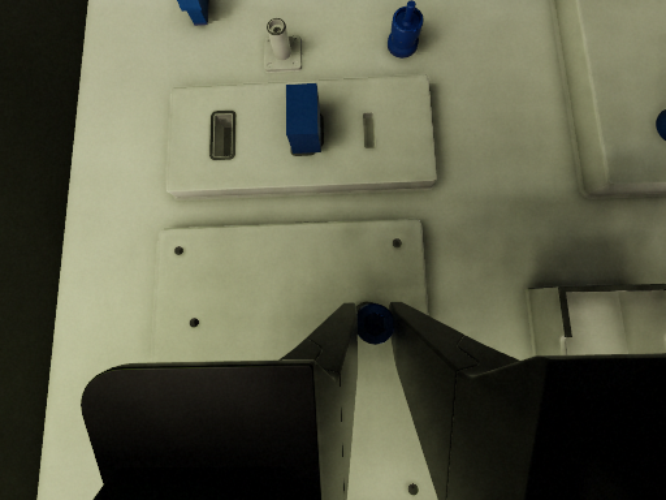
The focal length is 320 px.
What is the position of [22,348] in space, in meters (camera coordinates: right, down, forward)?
(-0.140, 0.044, 0.146)

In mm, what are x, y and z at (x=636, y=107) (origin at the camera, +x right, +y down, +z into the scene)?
(124, -58, 131)

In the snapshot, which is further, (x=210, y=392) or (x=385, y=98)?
(x=385, y=98)

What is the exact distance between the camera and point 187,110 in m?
0.144

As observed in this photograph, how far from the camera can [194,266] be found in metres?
0.133

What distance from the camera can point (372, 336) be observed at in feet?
0.332

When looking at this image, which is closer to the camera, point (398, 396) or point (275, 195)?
point (398, 396)

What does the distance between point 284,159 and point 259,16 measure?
0.081 m

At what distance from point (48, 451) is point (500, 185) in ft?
0.723

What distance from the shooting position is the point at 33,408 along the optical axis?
14.1 cm

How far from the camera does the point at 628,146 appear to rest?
0.129m

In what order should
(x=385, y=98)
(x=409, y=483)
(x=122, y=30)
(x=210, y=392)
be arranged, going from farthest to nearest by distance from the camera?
1. (x=122, y=30)
2. (x=385, y=98)
3. (x=409, y=483)
4. (x=210, y=392)

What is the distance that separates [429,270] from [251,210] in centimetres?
8.3

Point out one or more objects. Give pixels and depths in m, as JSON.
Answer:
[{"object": "small blue stepped cylinder", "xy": [401, 33], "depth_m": 0.140}, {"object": "small blue bolt", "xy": [381, 324], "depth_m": 0.106}]

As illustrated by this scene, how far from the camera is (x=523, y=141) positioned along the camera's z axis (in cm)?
14.5

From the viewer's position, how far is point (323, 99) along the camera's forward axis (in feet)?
0.467

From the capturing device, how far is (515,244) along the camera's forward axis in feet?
0.453

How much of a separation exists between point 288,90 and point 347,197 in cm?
4.9
